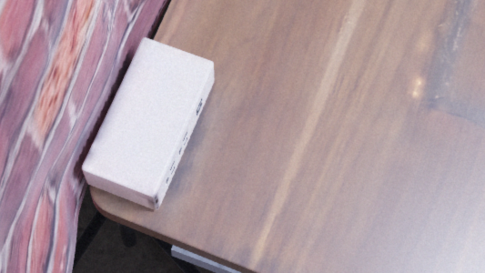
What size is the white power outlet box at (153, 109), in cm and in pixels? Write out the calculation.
Real size ~ 14.4 cm
Edges: (116, 195), (180, 50)
Size in pixels = sqrt((180 - 116)**2 + (195 - 50)**2) = 158 px
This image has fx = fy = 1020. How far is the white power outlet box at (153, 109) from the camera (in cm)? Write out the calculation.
Depth = focal length * real size / size in pixels = 1020 * 14.4 / 158 = 93.0 cm
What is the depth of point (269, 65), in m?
0.98
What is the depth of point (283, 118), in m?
0.96
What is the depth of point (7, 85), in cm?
62.7
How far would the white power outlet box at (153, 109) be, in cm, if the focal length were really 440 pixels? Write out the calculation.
Depth = focal length * real size / size in pixels = 440 * 14.4 / 158 = 40.1 cm
